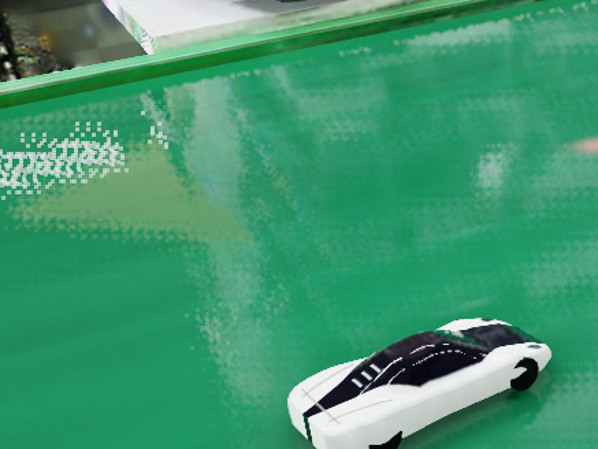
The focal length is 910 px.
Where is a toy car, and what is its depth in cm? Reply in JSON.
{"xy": [423, 362], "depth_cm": 24.0}
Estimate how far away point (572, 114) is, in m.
0.47
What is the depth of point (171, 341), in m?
0.30
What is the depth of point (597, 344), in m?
0.27
